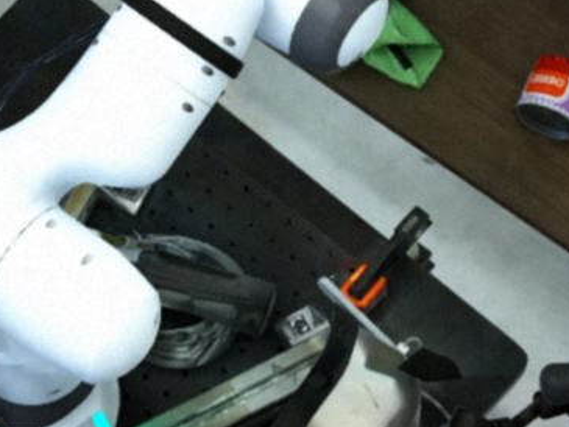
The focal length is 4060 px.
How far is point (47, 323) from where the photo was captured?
325.4 centimetres

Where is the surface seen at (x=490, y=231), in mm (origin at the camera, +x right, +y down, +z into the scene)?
(232, 20, 4577)

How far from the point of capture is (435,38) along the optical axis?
3890mm

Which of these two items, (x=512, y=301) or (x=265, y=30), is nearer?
(x=265, y=30)

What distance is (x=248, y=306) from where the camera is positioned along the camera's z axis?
3.652 metres

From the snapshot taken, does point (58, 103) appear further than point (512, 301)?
No

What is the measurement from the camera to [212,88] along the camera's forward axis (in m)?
3.283

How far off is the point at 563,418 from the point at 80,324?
1.340 metres

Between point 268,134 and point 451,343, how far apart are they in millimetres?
959

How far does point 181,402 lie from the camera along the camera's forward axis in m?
3.667

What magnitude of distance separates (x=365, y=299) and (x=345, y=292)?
20 millimetres

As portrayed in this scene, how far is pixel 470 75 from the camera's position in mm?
3874

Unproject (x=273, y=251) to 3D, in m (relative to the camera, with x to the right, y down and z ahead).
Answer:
(-0.010, 0.035, 3.724)

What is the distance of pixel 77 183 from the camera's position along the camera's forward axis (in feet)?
10.904

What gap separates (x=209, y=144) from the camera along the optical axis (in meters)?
3.765

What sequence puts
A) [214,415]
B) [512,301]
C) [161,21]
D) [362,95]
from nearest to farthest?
[161,21]
[214,415]
[362,95]
[512,301]

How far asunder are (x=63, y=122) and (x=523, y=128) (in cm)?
71.1
